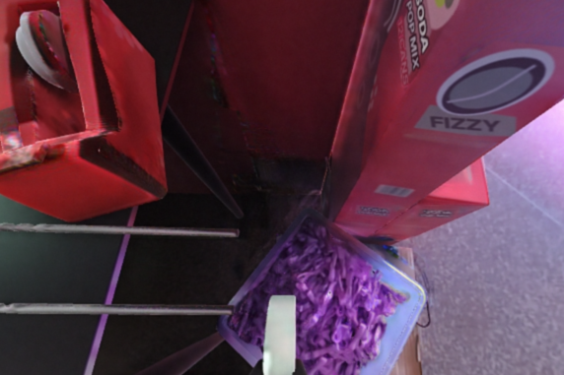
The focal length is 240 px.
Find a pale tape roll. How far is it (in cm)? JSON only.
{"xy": [285, 310], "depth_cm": 9.3}
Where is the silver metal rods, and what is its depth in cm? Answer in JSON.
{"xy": [176, 310], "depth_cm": 13.9}
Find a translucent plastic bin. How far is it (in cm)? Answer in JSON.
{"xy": [402, 318], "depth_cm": 46.2}
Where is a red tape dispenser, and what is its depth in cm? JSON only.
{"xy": [114, 117], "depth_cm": 14.0}
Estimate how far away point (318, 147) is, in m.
0.606
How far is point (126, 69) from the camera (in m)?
0.172
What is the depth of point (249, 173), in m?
0.757
